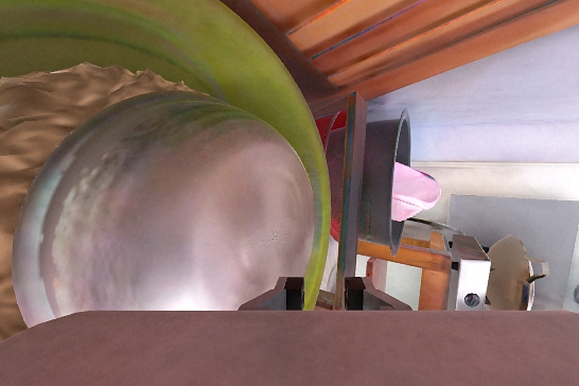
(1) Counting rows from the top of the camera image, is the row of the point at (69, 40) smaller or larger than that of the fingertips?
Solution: Smaller
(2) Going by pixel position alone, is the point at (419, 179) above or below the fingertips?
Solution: Above
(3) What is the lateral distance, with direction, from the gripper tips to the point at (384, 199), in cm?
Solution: Right 13.0cm
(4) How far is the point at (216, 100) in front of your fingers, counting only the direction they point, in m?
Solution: 0.074m
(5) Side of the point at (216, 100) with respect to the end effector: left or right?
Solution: Left
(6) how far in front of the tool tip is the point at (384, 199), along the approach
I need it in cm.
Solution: 33.5cm
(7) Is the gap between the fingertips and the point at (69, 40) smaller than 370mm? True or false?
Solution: True
